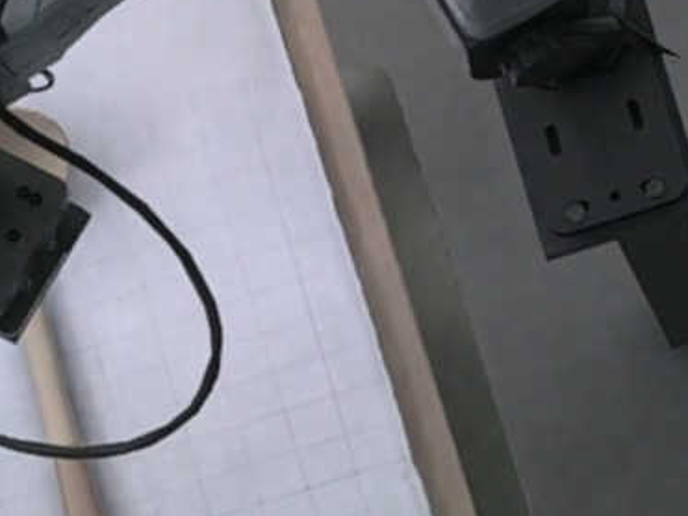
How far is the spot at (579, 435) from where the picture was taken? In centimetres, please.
296
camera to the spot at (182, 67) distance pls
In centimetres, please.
237
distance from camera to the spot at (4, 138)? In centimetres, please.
236
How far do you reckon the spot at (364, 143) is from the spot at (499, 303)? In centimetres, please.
57
